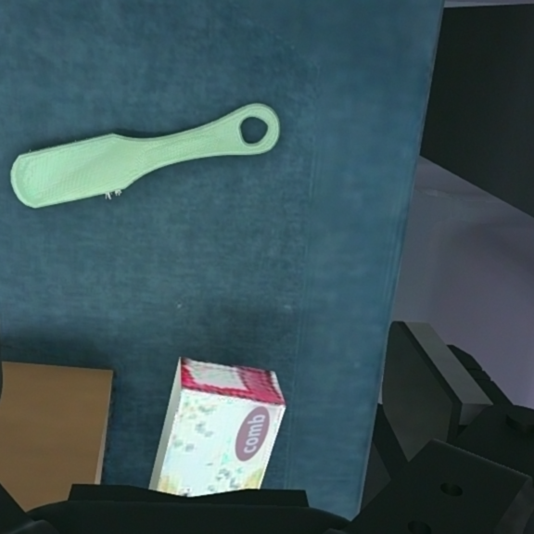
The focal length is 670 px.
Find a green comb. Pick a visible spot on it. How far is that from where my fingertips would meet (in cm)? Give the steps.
Where the fingertips would meet: at (192, 344), depth ≈ 15.4 cm
Green comb: at (39, 174), depth ≈ 40.3 cm
Forward = object depth - fingertip depth = 40.3 - 15.4 = 24.9 cm
Right of the fingertips ≈ -9.0 cm
Down from the fingertips ≈ -7.3 cm
Distance = √(forward² + right² + down²) = √(24.9² + (-9.0)² + (-7.3)²) = 27.5 cm
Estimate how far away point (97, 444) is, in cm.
38.8
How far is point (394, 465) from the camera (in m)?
0.783
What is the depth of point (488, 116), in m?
0.534
